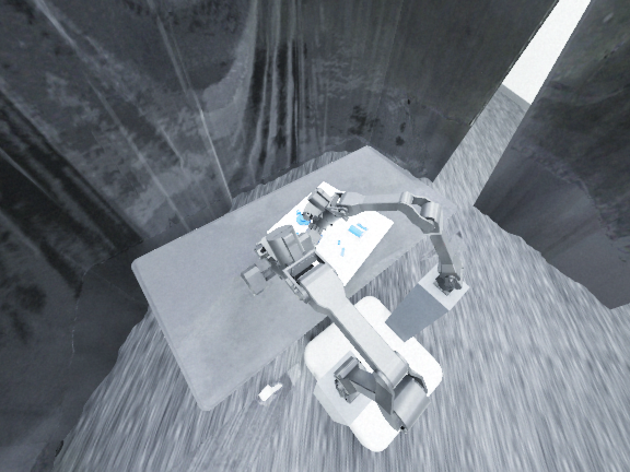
(1) Can you measure point (613, 192) to point (222, 161) in m? Roughly is fine. Number only.
Solution: 2.4
(2) If I'm looking through this camera, how far away is point (222, 161) in m? Roughly is fine. Number only.
Solution: 1.8
(3) How far back from the lens is point (441, 162) in m? Roughly is fine. Number only.
Solution: 2.1
(4) Work out how far point (510, 185) is from the camera's viewpoint. Measure in m. Roughly is fine. Number only.
Solution: 1.8
(5) checking depth order, point (374, 238) or point (613, 192) nearer the camera?
Solution: point (374, 238)
(6) Next, the distance between point (441, 162) and point (510, 185). Measure in m. Roughly is fine. Number only.
Solution: 0.5
(7) how far point (573, 449) from point (383, 443)
Measure in m. Roughly is fine. Number only.
Solution: 1.1
(8) Work out how far point (573, 449) is from the camera's viewpoint. Measure in m. Roughly is fine. Number only.
Solution: 1.2
